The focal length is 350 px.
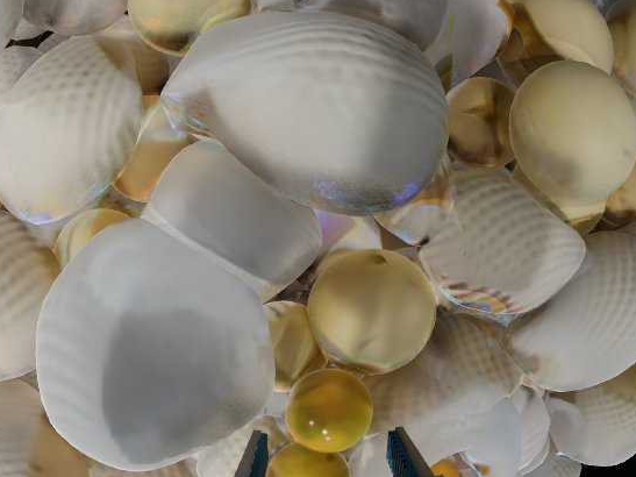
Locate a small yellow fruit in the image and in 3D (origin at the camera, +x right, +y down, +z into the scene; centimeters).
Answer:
(319, 410), at (0.1, 8.7, 16.4)

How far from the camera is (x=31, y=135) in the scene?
112mm

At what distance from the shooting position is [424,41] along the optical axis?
15.4 centimetres

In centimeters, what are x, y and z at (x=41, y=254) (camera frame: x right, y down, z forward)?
(-14.6, 1.3, 14.6)

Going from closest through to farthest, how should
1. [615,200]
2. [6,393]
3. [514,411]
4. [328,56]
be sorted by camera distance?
1. [328,56]
2. [6,393]
3. [514,411]
4. [615,200]

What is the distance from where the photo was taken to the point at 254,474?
0.369 ft

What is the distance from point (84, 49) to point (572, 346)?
1.016ft

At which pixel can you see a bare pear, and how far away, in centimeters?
(350, 322), 18.0 centimeters

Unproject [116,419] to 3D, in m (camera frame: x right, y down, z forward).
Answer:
(-0.062, 0.059, 0.089)

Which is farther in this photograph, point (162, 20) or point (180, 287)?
point (162, 20)

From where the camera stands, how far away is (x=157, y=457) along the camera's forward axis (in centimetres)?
10.1

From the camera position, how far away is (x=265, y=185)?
0.482ft

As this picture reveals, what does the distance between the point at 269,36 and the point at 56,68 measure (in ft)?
0.34

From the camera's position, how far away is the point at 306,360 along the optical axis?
19.0 cm

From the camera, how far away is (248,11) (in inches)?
6.77

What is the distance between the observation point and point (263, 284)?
147 millimetres

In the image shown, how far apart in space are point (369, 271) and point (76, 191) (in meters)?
0.15

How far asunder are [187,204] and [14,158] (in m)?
0.09

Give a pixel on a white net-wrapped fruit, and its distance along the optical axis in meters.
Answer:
[378, 101], 0.106 meters

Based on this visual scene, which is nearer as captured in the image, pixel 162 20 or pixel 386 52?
pixel 386 52
